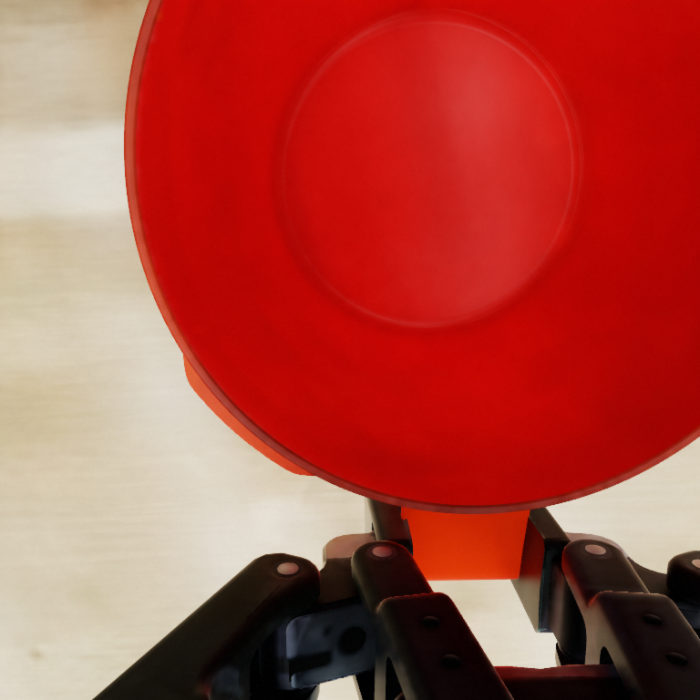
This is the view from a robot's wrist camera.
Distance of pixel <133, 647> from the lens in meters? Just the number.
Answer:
0.234
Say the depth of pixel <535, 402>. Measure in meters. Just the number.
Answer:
0.166
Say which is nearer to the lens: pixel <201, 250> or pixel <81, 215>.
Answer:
pixel <201, 250>
